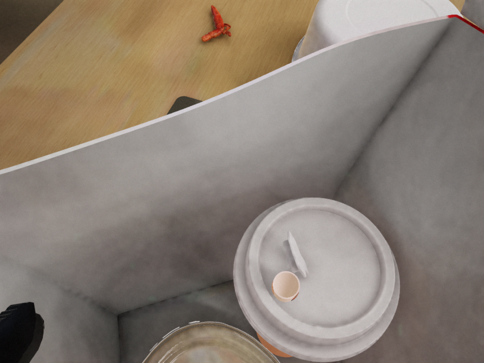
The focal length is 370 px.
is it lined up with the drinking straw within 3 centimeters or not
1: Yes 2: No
2
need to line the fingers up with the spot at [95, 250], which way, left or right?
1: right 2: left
2
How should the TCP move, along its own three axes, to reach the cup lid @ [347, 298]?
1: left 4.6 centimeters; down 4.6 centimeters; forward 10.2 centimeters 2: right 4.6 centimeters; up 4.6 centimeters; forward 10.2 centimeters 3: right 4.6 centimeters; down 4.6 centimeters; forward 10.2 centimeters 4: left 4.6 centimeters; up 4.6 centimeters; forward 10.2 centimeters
3
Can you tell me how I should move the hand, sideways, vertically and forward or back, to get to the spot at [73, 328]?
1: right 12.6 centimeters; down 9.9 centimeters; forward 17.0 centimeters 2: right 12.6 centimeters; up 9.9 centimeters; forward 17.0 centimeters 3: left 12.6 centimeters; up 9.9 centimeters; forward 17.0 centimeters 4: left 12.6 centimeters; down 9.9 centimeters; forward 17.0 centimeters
4
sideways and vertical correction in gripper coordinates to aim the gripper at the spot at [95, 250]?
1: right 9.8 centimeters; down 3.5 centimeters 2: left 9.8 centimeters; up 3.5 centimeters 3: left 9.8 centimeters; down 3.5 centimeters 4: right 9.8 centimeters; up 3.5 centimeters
3
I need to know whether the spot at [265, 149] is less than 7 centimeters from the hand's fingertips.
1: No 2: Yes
1
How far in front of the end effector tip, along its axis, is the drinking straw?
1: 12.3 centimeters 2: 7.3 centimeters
1
